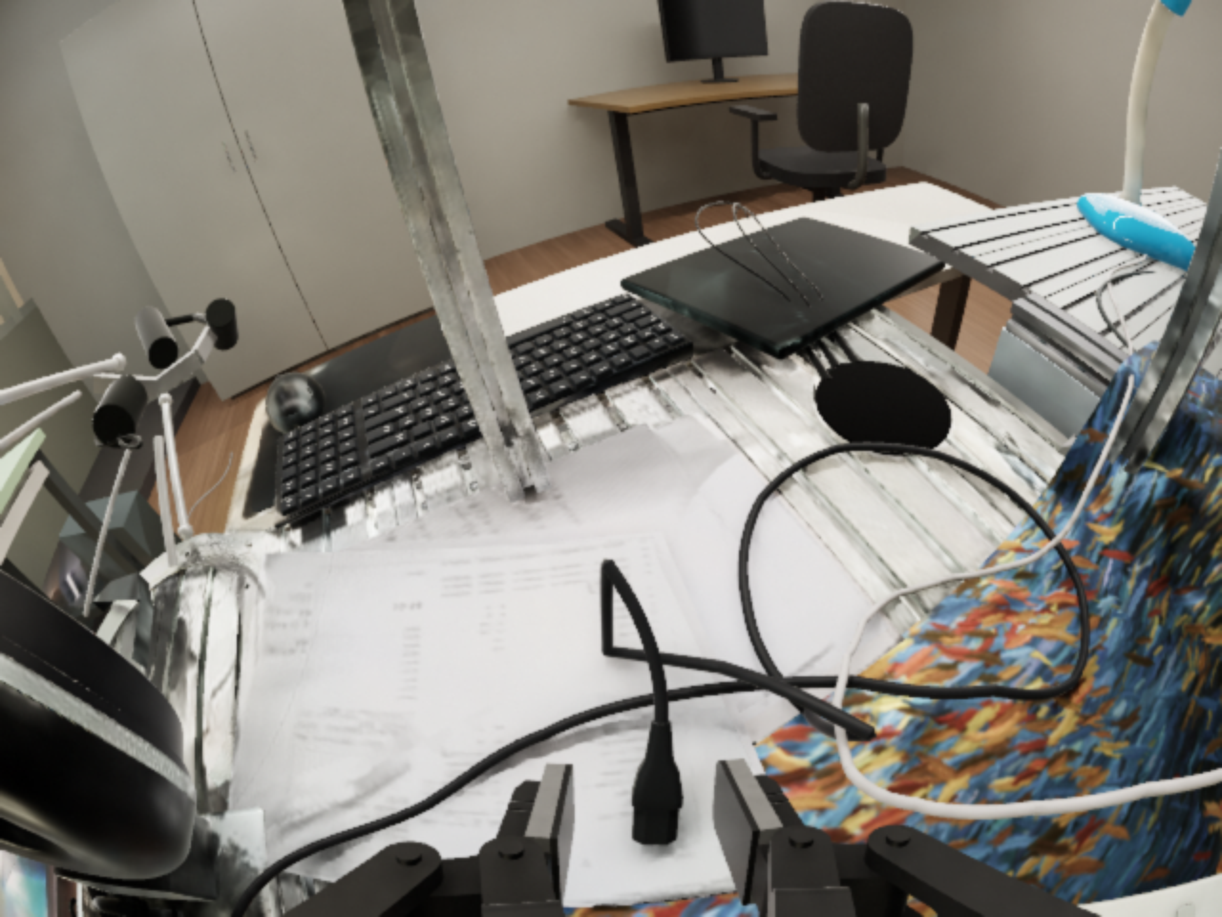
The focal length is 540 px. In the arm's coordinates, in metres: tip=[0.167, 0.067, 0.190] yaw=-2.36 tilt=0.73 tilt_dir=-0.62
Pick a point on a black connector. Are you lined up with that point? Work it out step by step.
Black connector: at (652, 822)
Going straight down, the gripper lands at: (666, 834)
Offset right in the image ≈ -0.005 m
Offset up in the image ≈ 0.005 m
Image right, in the arm's axes = (cos(yaw), sin(yaw)) = (cos(-2.36), sin(-2.36)) = (-0.710, -0.704)
Image up, in the arm's axes = (-sin(yaw), cos(yaw)) = (0.704, -0.710)
Move = offset right · image right + offset up · image up = -0.005 · (-0.710, -0.704) + 0.005 · (0.704, -0.710) = (0.007, 0.000) m
Target = tip + move = (0.167, 0.067) + (0.007, 0.000) = (0.174, 0.067) m
Length of the move = √(0.007² + 0.000²) = 0.007 m
Lined up (within 0.02 m)? 0.007 < 0.02, so yes
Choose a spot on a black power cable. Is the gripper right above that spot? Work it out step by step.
Black power cable: at (783, 688)
Going straight down, the gripper lands at: (666, 834)
Offset right in the image ≈ 0.049 m
Offset up in the image ≈ 0.047 m
Image right, in the arm's axes = (cos(yaw), sin(yaw)) = (cos(-2.36), sin(-2.36)) = (-0.710, -0.704)
Image up, in the arm's axes = (-sin(yaw), cos(yaw)) = (0.704, -0.710)
Move = offset right · image right + offset up · image up = 0.049 · (-0.710, -0.704) + 0.047 · (0.704, -0.710) = (-0.002, -0.068) m
Target = tip + move = (0.167, 0.067) + (-0.002, -0.068) = (0.165, -0.001) m
Length of the move = √((-0.002)² + (-0.068)²) = 0.068 m
Lined up (within 0.02 m)? 0.068 ≥ 0.02, so no
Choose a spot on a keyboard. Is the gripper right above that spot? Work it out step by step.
Keyboard: at (403, 434)
Going straight down, the gripper lands at: (666, 834)
Offset right in the image ≈ -0.193 m
Offset up in the image ≈ 0.287 m
Image right, in the arm's axes = (cos(yaw), sin(yaw)) = (cos(-2.36), sin(-2.36)) = (-0.710, -0.704)
Image up, in the arm's axes = (-sin(yaw), cos(yaw)) = (0.704, -0.710)
Move = offset right · image right + offset up · image up = -0.193 · (-0.710, -0.704) + 0.287 · (0.704, -0.710) = (0.339, -0.068) m
Target = tip + move = (0.167, 0.067) + (0.339, -0.068) = (0.506, -0.001) m
Length of the move = √(0.339² + (-0.068)²) = 0.346 m
Lined up (within 0.02 m)? 0.346 ≥ 0.02, so no
